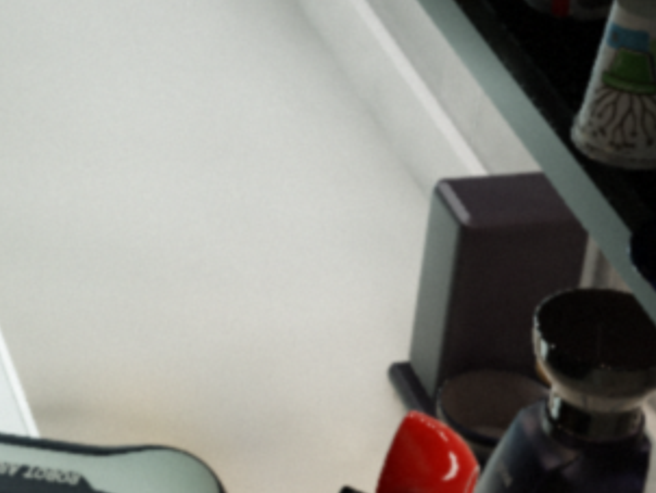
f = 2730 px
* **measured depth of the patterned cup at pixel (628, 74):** 209 centimetres
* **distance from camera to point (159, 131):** 346 centimetres
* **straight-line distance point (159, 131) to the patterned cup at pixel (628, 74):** 144 centimetres
